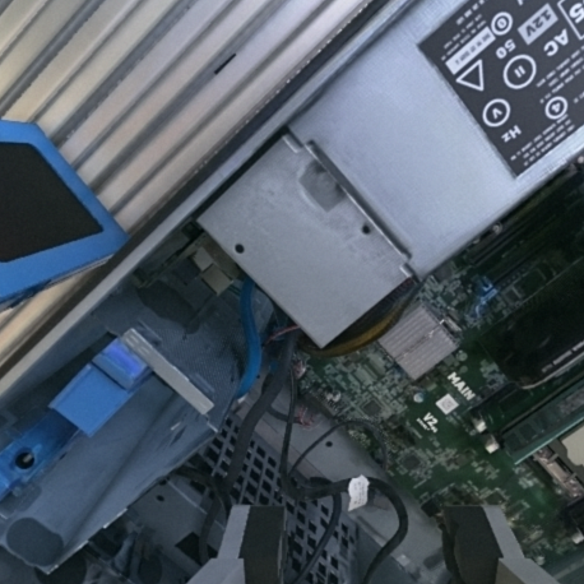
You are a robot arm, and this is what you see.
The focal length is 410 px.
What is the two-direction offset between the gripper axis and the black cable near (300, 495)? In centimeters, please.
2.6 centimeters to the left; 6.6 centimeters down
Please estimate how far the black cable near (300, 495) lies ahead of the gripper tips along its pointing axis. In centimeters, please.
7.4 centimeters
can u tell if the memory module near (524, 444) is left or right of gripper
Right
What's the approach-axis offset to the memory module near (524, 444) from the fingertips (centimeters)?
15.5 centimeters
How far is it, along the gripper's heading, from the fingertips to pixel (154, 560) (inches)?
3.7 inches
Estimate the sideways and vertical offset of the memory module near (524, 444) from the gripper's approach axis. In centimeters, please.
12.7 centimeters to the right; 10.1 centimeters down
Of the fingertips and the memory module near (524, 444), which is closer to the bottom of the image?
The fingertips
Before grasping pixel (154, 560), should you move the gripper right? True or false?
False
